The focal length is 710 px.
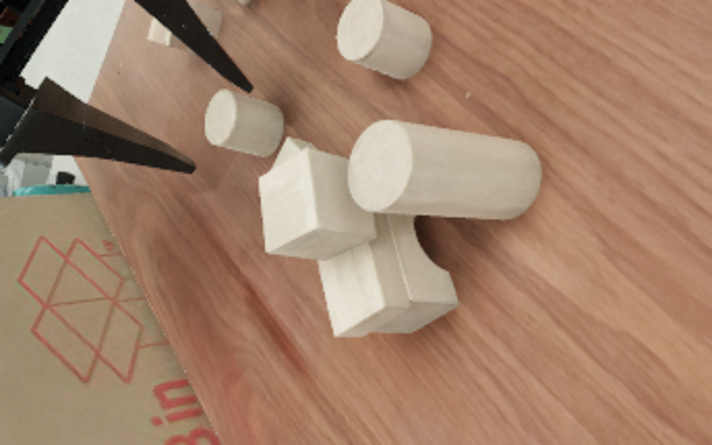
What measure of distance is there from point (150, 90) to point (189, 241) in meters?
0.128

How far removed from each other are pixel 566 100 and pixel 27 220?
43.9cm

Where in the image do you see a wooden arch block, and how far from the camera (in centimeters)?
(429, 299), 26.8 centimeters

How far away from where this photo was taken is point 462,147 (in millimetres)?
240

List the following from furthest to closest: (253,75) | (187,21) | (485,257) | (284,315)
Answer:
1. (253,75)
2. (284,315)
3. (187,21)
4. (485,257)

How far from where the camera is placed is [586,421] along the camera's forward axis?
23.0cm

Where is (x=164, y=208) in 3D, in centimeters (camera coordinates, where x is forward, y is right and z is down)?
(47.7, -12.2, -0.8)

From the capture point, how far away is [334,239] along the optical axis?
9.93 inches

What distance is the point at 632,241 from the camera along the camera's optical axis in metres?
0.227

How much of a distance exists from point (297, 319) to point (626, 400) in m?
0.181

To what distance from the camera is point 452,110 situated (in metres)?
0.298

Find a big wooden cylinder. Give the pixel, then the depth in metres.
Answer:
(448,185), 0.235 metres

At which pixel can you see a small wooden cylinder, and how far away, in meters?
(390, 36), 0.296 meters

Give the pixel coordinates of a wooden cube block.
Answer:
(313,191)

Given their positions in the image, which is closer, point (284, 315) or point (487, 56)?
point (487, 56)

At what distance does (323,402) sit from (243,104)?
6.12 inches

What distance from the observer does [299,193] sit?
0.815 feet

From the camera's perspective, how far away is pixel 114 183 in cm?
53.8

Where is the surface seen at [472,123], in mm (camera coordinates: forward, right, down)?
(288, 48, -40)

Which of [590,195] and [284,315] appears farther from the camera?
[284,315]

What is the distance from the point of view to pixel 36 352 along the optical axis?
0.450 metres
